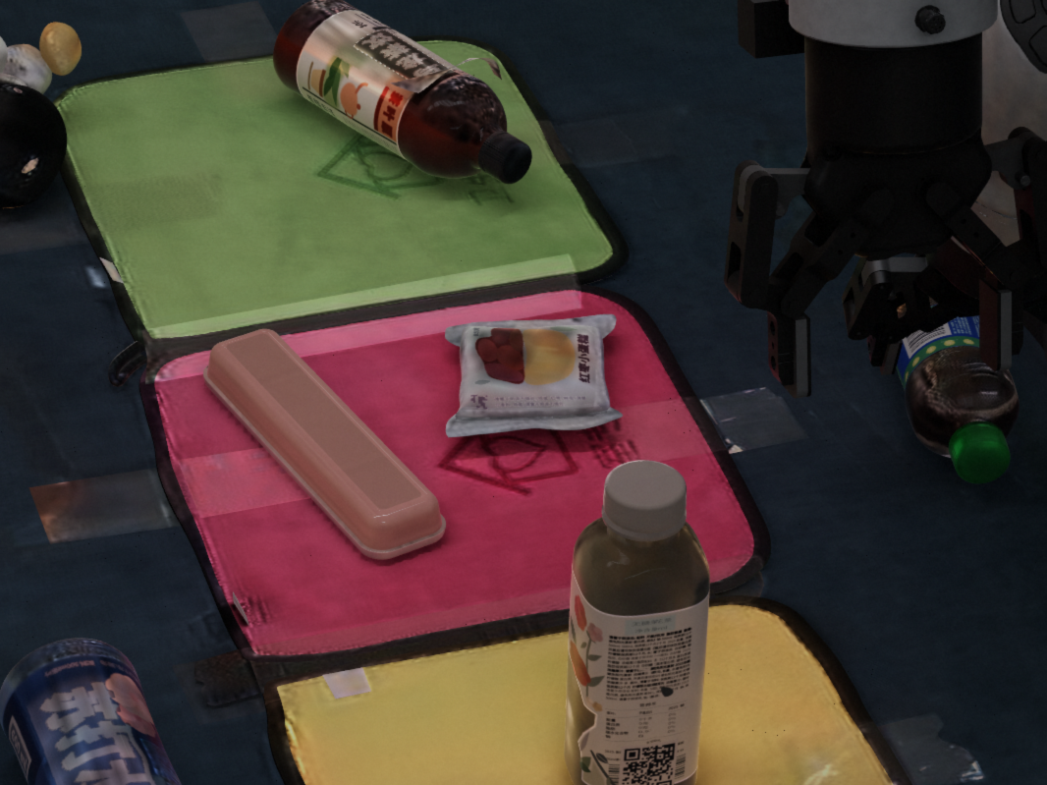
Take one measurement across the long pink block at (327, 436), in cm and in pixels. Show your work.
True size ≈ 4.6 cm
Endpoints: (294, 469), (353, 412)
Size in pixels = sqrt((353 - 294)^2 + (469 - 412)^2) = 82 px
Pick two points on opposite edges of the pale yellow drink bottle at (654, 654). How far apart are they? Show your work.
True size ≈ 6.7 cm
Endpoints: (567, 650), (706, 657)
Size in pixels = sqrt((706 - 567)^2 + (657 - 650)^2) = 139 px
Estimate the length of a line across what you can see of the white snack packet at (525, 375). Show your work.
True size ≈ 8.0 cm
Endpoints: (461, 379), (603, 371)
Size in pixels = sqrt((603 - 461)^2 + (379 - 371)^2) = 142 px
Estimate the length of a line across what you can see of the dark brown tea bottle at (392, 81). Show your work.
True size ≈ 6.5 cm
Endpoints: (361, 133), (416, 42)
Size in pixels = sqrt((416 - 361)^2 + (133 - 42)^2) = 106 px
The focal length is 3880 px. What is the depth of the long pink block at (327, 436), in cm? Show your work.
Distance = focal length * true size / size in pixels = 3880 * 4.6 / 82 = 217.7 cm
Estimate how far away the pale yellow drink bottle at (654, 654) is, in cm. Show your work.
Distance = focal length * true size / size in pixels = 3880 * 6.7 / 139 = 187.0 cm
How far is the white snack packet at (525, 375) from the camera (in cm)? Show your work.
Distance = focal length * true size / size in pixels = 3880 * 8.0 / 142 = 218.6 cm
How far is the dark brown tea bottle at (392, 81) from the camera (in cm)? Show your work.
Distance = focal length * true size / size in pixels = 3880 * 6.5 / 106 = 237.9 cm
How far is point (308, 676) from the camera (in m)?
1.974
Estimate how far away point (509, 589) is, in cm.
203.3
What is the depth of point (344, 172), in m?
2.358
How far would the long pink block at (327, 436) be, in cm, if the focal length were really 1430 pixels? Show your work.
Distance = focal length * true size / size in pixels = 1430 * 4.6 / 82 = 80.2 cm
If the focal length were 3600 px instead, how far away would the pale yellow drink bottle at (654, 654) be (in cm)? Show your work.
Distance = focal length * true size / size in pixels = 3600 * 6.7 / 139 = 173.5 cm
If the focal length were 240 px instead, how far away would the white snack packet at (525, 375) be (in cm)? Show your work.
Distance = focal length * true size / size in pixels = 240 * 8.0 / 142 = 13.5 cm
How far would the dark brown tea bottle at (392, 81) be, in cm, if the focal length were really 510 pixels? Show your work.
Distance = focal length * true size / size in pixels = 510 * 6.5 / 106 = 31.3 cm
